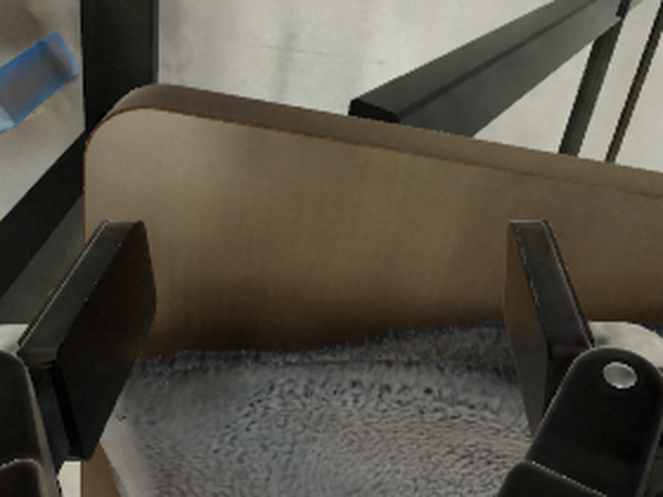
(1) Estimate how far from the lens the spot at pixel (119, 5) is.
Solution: 78.3 cm.
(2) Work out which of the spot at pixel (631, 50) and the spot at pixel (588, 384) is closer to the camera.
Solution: The spot at pixel (588, 384).
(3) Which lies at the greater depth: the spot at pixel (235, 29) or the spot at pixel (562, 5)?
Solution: The spot at pixel (235, 29).
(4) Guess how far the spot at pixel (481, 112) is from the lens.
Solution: 24.7 cm.
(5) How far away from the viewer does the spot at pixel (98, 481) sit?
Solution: 23.4 cm.
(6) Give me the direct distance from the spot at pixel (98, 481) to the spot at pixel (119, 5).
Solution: 66.3 cm.
